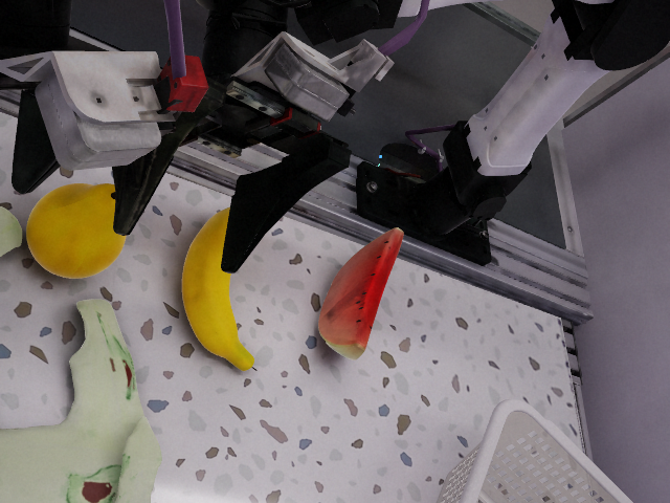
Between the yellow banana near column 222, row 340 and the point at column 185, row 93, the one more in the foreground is the point at column 185, row 93.
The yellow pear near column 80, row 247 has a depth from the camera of 728 millimeters.
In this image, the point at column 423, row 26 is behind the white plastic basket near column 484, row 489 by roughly 332 millimeters.
